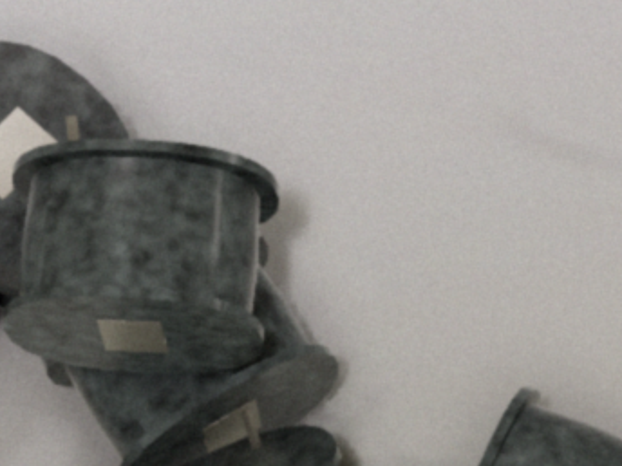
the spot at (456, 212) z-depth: 617 mm
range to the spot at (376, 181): 620 mm
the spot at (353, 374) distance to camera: 610 mm
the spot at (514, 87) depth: 623 mm
